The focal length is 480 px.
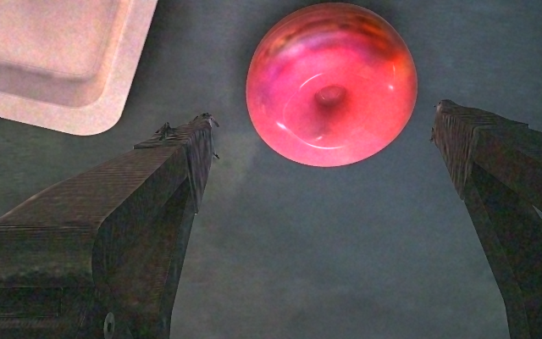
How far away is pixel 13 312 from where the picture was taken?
0.076 meters

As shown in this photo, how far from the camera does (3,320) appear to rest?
2.94 inches

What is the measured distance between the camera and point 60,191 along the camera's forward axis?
3.70 inches

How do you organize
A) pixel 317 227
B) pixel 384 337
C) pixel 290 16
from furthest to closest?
pixel 384 337 → pixel 317 227 → pixel 290 16

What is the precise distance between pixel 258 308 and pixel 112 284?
18.3cm

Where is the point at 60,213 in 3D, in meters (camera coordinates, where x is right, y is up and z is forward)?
(-0.037, -0.008, 0.084)

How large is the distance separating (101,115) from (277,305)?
6.37 inches

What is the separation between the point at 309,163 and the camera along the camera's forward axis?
17.6 cm

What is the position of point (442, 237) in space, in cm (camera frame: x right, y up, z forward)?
(8.7, -3.5, 24.3)

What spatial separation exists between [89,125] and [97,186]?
0.092 metres

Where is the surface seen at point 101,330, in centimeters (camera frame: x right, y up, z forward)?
(-2.8, -2.7, 7.9)

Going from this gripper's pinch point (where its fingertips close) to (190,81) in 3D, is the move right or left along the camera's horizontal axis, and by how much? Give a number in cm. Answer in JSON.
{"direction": "left", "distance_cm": 4.7}

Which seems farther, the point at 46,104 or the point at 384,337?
the point at 384,337

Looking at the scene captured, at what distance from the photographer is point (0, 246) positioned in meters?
0.078

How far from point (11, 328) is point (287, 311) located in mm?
229

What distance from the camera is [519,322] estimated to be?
0.359ft

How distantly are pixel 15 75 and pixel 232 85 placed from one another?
3.08 inches

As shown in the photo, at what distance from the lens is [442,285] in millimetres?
271

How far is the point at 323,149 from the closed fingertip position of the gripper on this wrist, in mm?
20

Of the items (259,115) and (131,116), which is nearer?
(259,115)

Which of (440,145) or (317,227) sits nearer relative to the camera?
(440,145)

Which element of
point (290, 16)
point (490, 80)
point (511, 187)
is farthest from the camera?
point (490, 80)

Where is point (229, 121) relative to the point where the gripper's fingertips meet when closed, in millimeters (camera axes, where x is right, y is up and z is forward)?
(-33, 4, 43)

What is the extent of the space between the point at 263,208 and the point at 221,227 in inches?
0.98

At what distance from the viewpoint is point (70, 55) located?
0.171m

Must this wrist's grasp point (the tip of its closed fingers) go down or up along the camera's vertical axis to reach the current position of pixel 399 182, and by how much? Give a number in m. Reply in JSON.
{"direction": "down", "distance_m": 0.022}

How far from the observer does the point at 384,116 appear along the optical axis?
15.9 cm
